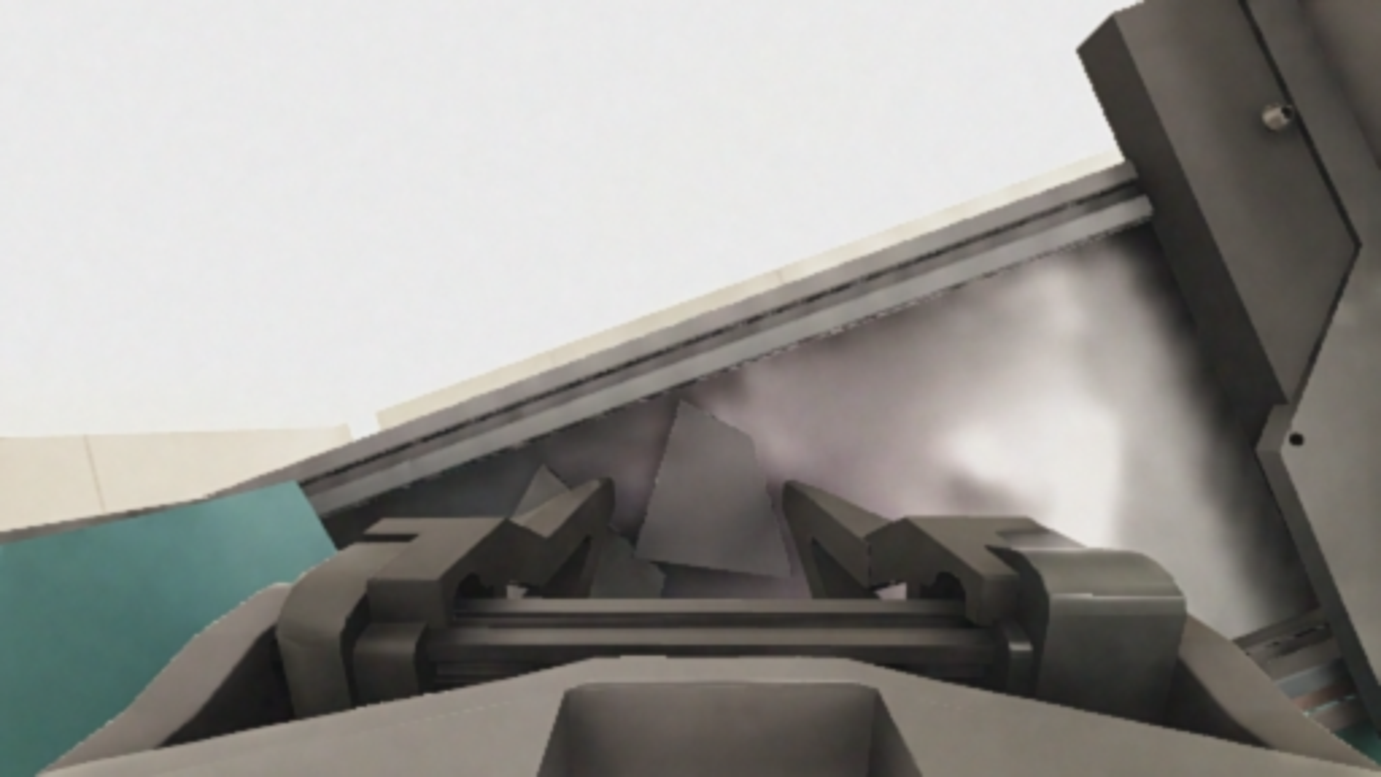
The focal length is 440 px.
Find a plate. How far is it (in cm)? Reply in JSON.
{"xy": [708, 527], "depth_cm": 15.5}
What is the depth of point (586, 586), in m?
0.126
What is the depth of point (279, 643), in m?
0.063
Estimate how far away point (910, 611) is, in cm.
7.2
